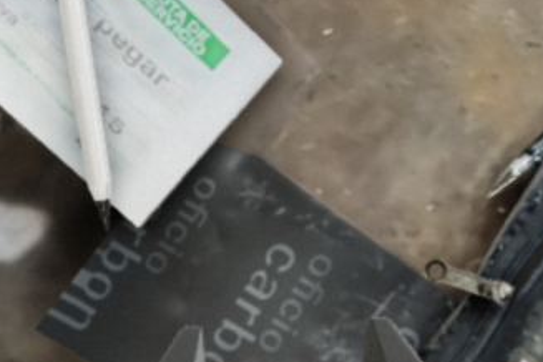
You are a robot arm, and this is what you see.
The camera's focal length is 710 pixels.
L/R of the open white receipt book near (163, 22) w.r.t. gripper: left
the white pen near (98, 181) forward distance from tips along the approach axis: 0.149 m
depth of the open white receipt book near (163, 22): 0.284 m
the surface at (498, 289) left/right of gripper: right
